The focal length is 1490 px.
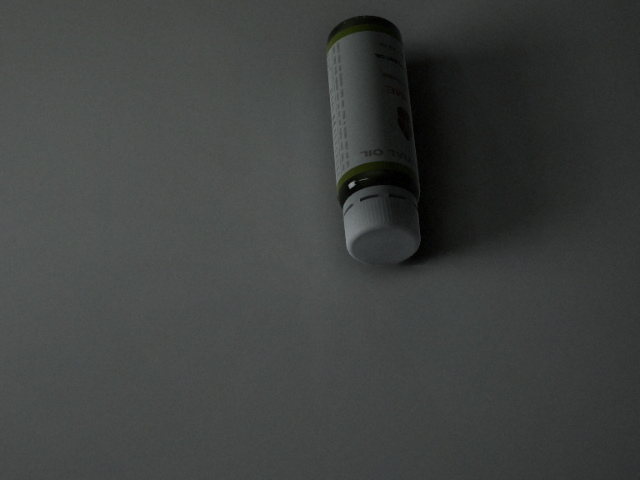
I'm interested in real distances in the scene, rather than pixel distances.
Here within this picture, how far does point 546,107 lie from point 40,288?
0.161 meters

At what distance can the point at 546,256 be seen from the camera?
1.382 feet

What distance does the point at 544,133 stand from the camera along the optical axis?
445mm

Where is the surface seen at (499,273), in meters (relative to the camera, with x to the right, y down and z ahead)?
(0.051, 0.010, 0.421)

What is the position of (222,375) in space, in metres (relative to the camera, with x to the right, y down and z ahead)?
(-0.027, 0.038, 0.418)

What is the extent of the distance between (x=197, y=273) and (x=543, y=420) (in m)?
0.112

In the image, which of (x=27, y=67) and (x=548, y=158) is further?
(x=27, y=67)

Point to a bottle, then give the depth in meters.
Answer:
[368,54], 0.441 meters

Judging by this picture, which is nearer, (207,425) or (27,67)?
(207,425)

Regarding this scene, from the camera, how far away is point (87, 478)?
0.407 metres

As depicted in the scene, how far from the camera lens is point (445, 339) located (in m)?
0.412

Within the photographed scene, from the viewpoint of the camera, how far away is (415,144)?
17.75 inches

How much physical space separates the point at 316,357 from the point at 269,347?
1.4 cm

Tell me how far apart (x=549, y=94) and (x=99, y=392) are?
0.529 feet

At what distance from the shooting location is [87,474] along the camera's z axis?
408mm

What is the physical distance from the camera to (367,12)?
0.484 metres

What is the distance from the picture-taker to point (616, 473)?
1.253ft
